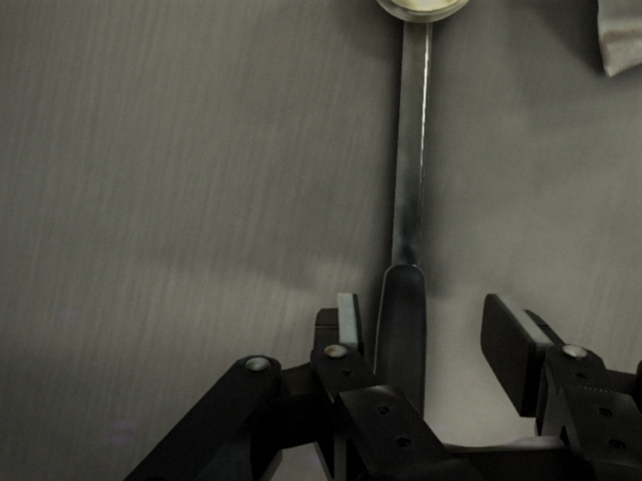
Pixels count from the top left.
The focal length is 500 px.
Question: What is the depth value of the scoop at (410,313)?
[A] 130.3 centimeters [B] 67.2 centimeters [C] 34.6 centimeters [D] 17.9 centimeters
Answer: [D] 17.9 centimeters

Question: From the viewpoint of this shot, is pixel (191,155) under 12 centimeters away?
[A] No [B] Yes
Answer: [A] No

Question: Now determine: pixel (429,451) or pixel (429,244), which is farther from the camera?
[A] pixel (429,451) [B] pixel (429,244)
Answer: [B] pixel (429,244)

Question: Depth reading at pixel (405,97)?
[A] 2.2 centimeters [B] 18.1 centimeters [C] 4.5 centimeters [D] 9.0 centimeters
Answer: [B] 18.1 centimeters

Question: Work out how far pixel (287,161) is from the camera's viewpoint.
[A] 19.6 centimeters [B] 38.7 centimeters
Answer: [A] 19.6 centimeters

